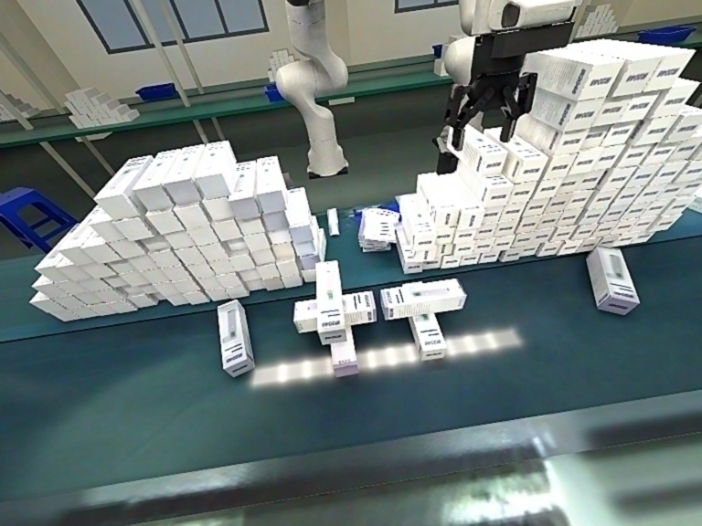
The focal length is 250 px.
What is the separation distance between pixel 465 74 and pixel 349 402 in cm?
111.0

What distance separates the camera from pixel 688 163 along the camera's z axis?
0.514m

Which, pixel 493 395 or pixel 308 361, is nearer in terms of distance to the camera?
pixel 493 395

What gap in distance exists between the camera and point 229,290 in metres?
0.663

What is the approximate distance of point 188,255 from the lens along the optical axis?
0.564 metres

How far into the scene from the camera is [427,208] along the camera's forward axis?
2.064ft

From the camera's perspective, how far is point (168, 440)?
478mm

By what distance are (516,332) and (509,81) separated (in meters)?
0.480

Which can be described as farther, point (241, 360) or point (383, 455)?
point (241, 360)

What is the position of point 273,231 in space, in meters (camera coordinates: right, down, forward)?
(-0.175, -0.072, 0.578)

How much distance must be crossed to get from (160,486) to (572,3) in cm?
90.2

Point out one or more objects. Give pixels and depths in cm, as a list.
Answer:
- white box (268,191): 49.7 cm
- carton (493,189): 51.5 cm

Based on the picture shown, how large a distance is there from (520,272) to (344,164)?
80.2 centimetres

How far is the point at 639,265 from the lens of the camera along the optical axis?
645 millimetres

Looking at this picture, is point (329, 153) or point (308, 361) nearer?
point (308, 361)

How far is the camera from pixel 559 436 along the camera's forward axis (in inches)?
16.39

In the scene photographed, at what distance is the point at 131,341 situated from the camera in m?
0.638

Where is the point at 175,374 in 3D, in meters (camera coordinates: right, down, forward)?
(-0.391, 0.249, 0.566)
